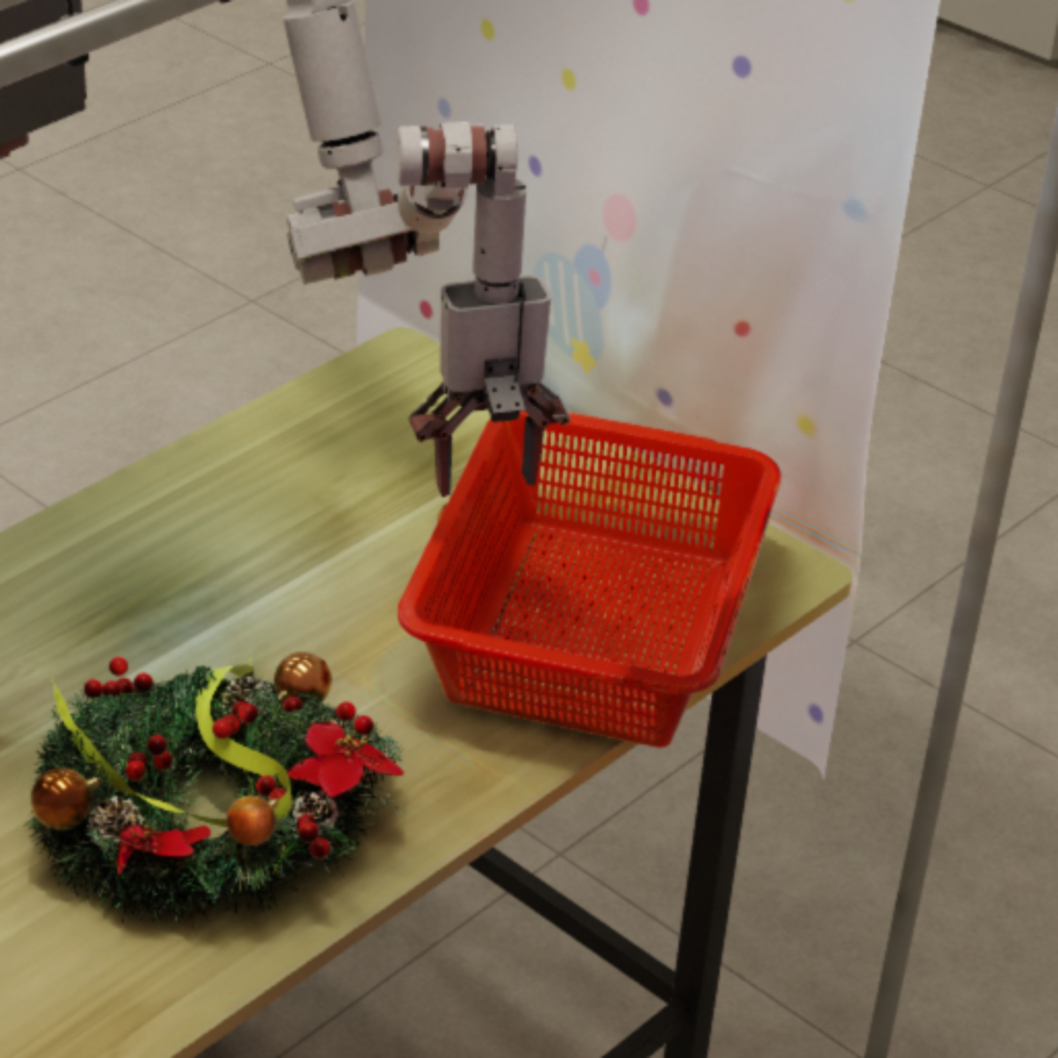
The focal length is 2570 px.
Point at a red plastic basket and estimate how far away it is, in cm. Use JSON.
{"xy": [458, 638], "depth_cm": 213.6}
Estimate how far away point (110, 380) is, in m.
3.977
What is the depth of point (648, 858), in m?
3.149
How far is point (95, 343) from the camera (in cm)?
406.1
